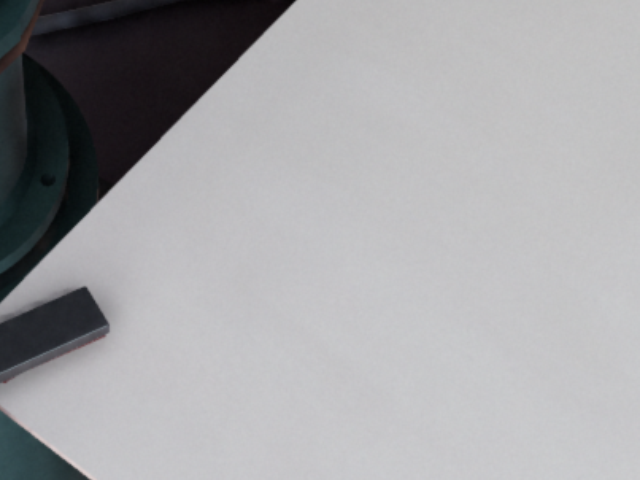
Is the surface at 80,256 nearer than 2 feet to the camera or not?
No.
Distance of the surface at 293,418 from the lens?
4.5 feet.
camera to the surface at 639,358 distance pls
4.6 feet.
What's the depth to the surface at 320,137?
4.7 feet.
